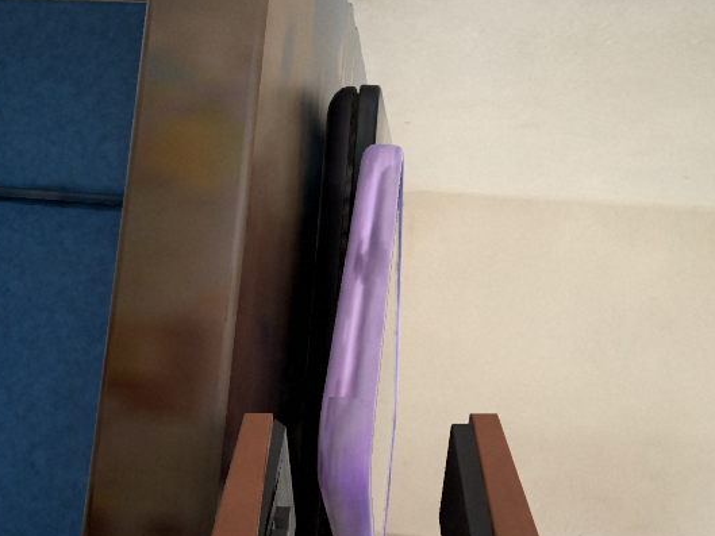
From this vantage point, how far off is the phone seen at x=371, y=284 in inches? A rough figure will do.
around 5 in
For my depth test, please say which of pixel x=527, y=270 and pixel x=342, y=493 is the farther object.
pixel x=527, y=270
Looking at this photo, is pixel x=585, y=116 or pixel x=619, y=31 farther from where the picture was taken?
pixel x=585, y=116
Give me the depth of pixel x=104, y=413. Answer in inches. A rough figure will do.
around 5 in
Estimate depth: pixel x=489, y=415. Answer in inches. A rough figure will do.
around 4 in
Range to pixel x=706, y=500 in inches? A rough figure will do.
around 34 in
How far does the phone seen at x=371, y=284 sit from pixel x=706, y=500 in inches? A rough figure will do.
around 36 in
